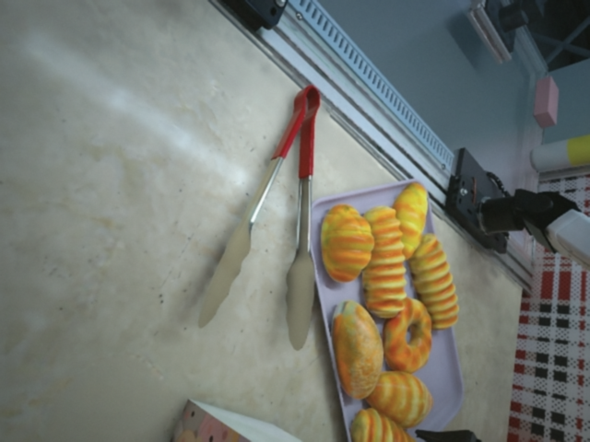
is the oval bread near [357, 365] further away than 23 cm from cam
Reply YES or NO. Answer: YES.
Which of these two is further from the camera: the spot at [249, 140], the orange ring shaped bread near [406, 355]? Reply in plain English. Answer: The orange ring shaped bread near [406, 355], it's more distant.
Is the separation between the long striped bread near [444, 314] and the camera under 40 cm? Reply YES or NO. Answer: NO.
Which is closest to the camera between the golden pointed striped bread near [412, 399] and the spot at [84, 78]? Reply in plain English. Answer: The spot at [84, 78] is closest.
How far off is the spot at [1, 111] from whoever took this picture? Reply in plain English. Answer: It's roughly 26.9 cm from the lens.
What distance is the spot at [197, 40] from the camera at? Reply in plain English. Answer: About 37.5 cm.
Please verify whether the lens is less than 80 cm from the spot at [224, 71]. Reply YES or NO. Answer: YES.
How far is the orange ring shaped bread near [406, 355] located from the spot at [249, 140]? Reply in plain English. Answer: That's roughly 35.2 cm.
